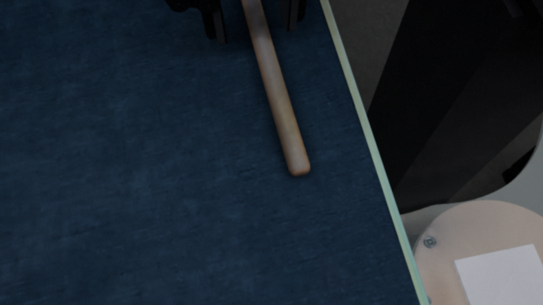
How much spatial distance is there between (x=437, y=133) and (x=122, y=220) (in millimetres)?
401

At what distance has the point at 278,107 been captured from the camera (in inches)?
12.99

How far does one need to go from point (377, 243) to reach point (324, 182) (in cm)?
5.2

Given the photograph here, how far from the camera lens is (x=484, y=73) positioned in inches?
18.01

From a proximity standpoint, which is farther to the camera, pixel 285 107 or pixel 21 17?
pixel 21 17

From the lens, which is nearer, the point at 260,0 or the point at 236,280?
the point at 236,280

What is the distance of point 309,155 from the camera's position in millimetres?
329

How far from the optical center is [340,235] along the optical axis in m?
0.306

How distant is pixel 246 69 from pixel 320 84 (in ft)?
0.185

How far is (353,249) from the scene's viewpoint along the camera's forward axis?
30.2 cm

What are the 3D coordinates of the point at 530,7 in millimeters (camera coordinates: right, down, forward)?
(200, -112, 372)

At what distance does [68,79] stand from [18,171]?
7.8cm

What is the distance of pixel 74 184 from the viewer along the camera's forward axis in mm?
322

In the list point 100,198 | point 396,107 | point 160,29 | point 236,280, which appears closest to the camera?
point 236,280

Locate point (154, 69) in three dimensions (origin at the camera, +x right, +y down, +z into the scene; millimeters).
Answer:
(-89, -63, 359)

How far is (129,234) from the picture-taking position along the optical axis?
0.308m

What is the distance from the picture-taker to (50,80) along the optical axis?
14.02 inches

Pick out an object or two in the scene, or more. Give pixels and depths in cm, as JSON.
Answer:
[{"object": "wooden drumstick", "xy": [263, 47], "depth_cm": 35.0}]
